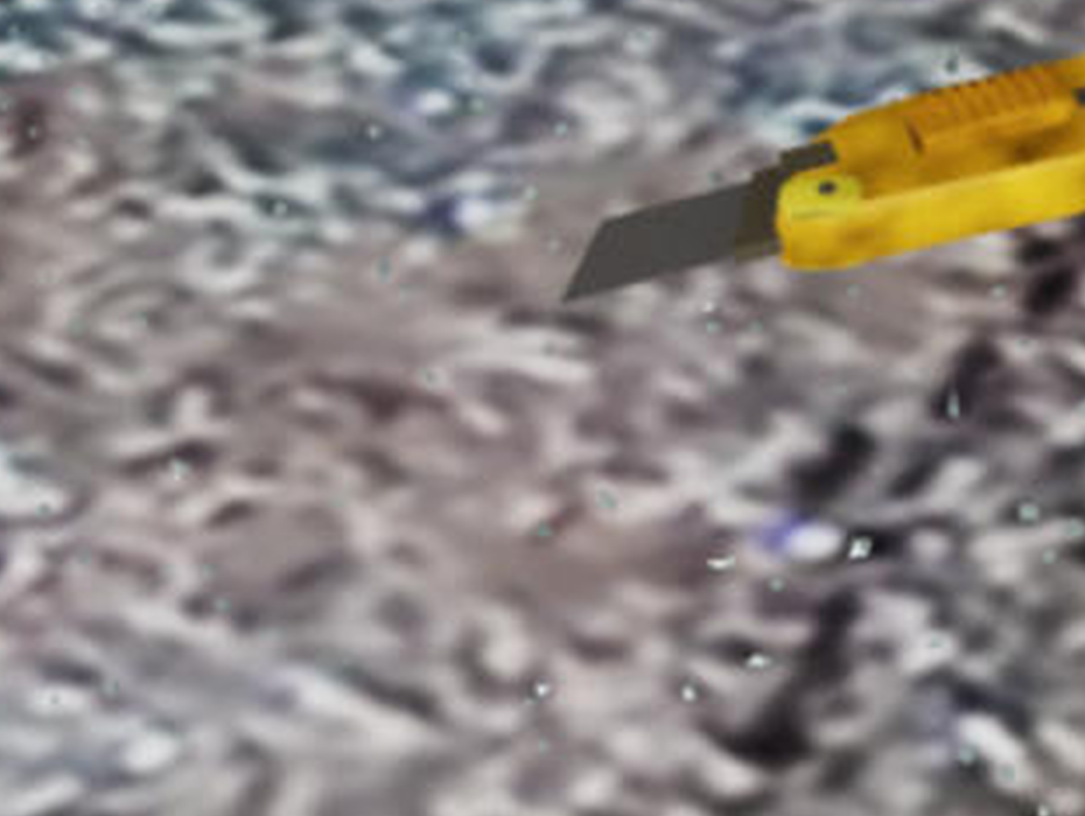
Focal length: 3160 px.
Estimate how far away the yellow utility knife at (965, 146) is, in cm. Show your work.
True size ≈ 2.5 cm
Edge pixels: (951, 84), (987, 234)
Size in the image = √((987 − 951)² + (234 − 84)²) = 154 px
Depth = focal length × true size ÷ size in the image = 3160 × 2.5 ÷ 154 = 51.3 cm
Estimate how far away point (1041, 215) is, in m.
0.51
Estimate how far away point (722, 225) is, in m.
0.52
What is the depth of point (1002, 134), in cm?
50.9
